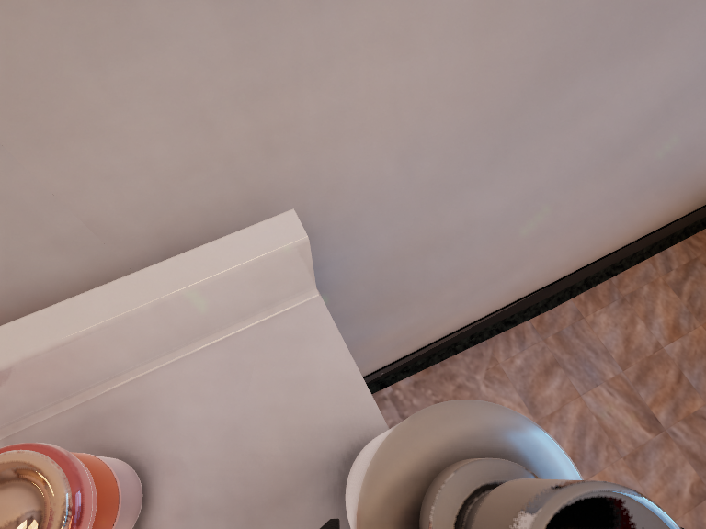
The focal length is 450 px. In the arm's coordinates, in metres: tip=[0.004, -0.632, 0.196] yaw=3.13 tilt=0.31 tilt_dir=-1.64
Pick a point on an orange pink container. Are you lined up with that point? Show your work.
Orange pink container: pixel (112, 486)
Where the gripper would land: (417, 507)
Gap right in the picture ~ -0.132 m
Gap up in the picture ~ 0.017 m
Picture right, in the arm's axes = (cos(yaw), sin(yaw)) = (cos(3.13), sin(3.13)) = (-1.000, 0.012)
Picture up, in the arm's axes = (-sin(yaw), cos(yaw)) = (-0.012, -1.000)
Move = gap right * picture right + gap up * picture up = -0.132 * (-1.000, 0.012) + 0.017 * (-0.012, -1.000) = (0.132, -0.019) m
Target = tip + move = (0.004, -0.632) + (0.132, -0.019) = (0.136, -0.651) m
Length of the move = sqrt(0.132**2 + (-0.019)**2) = 0.133 m
Lined up (within 0.02 m)? 0.133 >= 0.02, so no
